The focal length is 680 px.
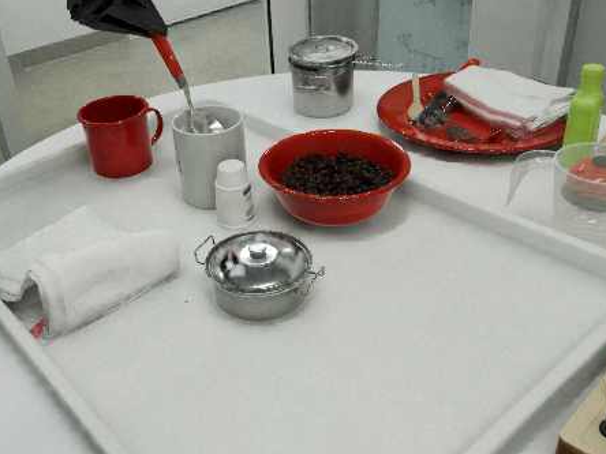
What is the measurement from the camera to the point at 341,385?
54.4cm

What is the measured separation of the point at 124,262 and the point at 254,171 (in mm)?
271

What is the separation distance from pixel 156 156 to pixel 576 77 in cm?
119.5

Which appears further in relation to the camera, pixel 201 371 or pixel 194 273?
pixel 194 273

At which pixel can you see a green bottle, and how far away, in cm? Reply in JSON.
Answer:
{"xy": [584, 120], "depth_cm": 78.7}

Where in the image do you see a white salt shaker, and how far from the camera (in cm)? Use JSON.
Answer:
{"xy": [236, 194], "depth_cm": 71.2}

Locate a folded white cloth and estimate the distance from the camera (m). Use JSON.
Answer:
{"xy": [535, 111], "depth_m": 0.887}

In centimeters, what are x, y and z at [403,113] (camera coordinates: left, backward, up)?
(-13.6, -94.6, 15.7)

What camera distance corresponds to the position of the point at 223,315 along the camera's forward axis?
0.617 metres

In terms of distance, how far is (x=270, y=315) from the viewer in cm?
60.1

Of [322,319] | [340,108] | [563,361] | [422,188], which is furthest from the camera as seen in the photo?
[340,108]

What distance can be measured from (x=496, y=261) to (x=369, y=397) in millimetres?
218

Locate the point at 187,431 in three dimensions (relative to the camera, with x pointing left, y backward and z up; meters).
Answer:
(0.087, -0.509, -0.154)

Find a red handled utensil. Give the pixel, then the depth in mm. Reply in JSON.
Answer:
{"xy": [161, 44], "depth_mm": 730}

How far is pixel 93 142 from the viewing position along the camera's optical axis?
81.0cm

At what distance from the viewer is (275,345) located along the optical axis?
1.913ft

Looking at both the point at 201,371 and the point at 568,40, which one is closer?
the point at 201,371

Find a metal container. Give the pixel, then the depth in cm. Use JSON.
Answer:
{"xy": [333, 87], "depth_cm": 94.8}

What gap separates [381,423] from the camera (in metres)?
0.513

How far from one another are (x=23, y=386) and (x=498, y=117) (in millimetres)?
658

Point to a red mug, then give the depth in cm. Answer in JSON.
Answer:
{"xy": [128, 135], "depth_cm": 80.7}

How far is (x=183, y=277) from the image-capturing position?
26.19 inches

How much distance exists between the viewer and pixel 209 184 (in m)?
0.747
